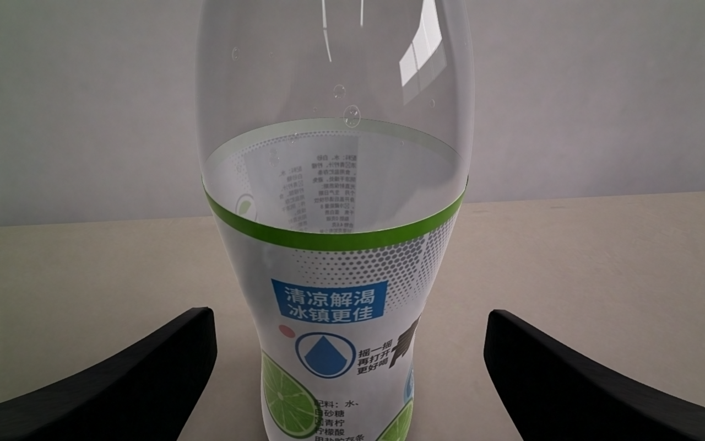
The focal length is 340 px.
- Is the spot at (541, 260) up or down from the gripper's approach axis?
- Down
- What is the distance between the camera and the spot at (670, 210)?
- About 33.7 centimetres
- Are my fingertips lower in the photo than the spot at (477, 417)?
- No
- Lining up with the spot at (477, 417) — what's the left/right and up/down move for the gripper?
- Right: 6.3 centimetres / down: 7.0 centimetres
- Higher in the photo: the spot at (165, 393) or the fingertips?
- The fingertips
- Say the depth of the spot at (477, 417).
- About 17.0 centimetres
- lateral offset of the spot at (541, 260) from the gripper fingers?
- Right: 15.2 centimetres
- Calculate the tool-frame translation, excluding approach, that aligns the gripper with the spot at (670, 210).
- Right: 31.6 centimetres / down: 1.6 centimetres
